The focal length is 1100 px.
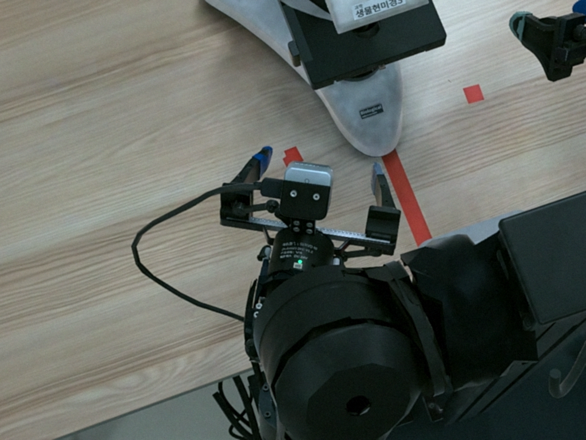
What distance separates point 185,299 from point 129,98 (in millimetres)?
284

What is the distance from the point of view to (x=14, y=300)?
3.991 feet

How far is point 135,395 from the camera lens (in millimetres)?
1184

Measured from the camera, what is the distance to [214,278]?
1213 mm

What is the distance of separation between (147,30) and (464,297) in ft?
2.37

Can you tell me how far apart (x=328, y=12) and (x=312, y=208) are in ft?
0.76

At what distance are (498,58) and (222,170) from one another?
1.118 feet

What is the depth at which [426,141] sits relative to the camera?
4.076 feet

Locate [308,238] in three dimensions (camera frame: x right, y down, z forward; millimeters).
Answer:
(14, 16, 996)

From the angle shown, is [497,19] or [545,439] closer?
[497,19]

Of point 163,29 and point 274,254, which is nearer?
point 274,254

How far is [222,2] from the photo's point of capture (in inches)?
49.42

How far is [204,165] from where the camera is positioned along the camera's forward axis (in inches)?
49.09

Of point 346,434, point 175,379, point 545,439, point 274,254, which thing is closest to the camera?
point 346,434

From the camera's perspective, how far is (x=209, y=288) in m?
1.21

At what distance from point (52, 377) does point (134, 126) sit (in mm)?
296

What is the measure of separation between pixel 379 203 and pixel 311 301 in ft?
1.19

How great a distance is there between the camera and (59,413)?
118.2 cm

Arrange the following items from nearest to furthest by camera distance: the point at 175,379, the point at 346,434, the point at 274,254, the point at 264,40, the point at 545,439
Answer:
1. the point at 346,434
2. the point at 274,254
3. the point at 175,379
4. the point at 264,40
5. the point at 545,439

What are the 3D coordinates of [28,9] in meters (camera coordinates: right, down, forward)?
(-0.313, -0.249, 1.306)

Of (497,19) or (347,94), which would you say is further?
(497,19)

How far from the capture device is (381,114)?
3.923ft

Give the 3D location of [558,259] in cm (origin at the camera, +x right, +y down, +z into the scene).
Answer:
(15.7, 2.3, 65.1)
